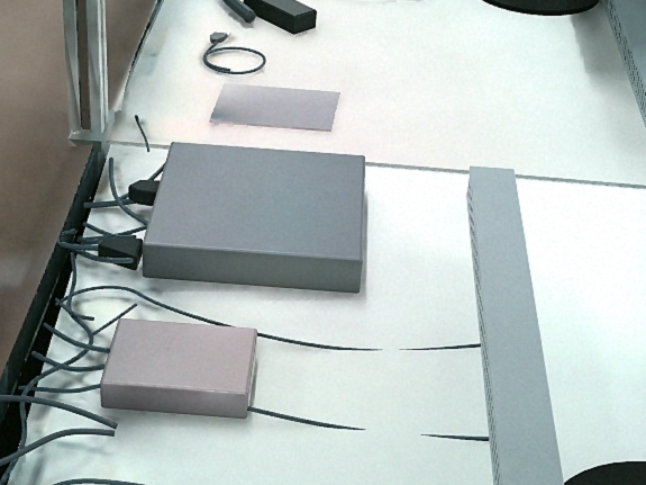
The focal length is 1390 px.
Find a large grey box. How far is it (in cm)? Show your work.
Position in the image: (238, 212)
Opposite edges: (151, 208), (363, 224)
Apparent span = √((363 − 151)² + (224 − 208)²) = 213 px
Actual span ≈ 21.9 cm
Depth = focal length × actual span / apparent span = 1390 × 21.9 / 213 = 142.9 cm
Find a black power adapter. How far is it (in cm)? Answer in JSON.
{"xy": [278, 7], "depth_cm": 195.0}
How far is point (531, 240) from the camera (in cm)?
150.0
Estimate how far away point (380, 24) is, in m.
1.989
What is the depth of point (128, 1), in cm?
198.3
